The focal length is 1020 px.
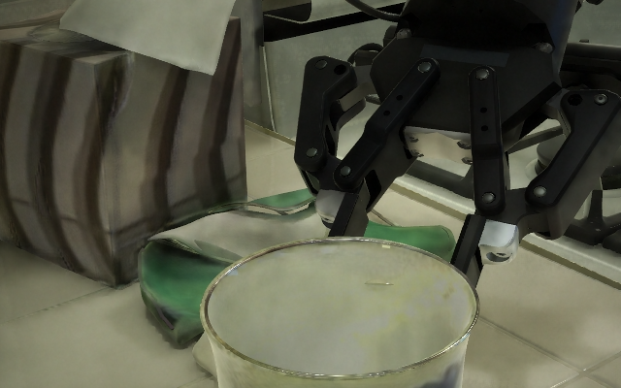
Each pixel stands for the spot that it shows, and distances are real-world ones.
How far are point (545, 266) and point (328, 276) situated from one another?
232 mm

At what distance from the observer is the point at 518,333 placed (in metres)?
0.51

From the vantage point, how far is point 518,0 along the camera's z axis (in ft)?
1.36

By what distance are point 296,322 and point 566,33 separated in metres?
0.17

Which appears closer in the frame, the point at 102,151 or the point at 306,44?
the point at 102,151

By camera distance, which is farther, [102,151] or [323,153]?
[102,151]

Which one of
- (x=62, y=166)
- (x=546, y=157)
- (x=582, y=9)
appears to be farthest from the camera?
(x=582, y=9)

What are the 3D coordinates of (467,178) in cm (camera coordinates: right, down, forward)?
(10.7, -1.0, 69.6)

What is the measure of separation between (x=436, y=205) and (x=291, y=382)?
377 mm

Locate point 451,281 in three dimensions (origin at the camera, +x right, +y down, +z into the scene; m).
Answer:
(0.049, 0.030, 0.351)

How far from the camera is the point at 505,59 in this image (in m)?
0.43

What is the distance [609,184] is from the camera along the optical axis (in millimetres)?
736

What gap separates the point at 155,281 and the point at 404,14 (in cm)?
19.5

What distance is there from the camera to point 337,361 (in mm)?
388

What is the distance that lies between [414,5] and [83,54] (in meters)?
0.18

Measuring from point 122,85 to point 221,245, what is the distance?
0.330 ft

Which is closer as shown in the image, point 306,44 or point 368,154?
point 368,154

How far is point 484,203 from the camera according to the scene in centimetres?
39.0

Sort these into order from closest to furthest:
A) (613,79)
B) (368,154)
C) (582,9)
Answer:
1. (368,154)
2. (613,79)
3. (582,9)

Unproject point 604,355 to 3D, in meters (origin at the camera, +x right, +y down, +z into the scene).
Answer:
(0.140, 0.077, 0.486)

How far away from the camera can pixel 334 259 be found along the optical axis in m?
0.38

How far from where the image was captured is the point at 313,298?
37.8 cm

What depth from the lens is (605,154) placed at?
1.329ft
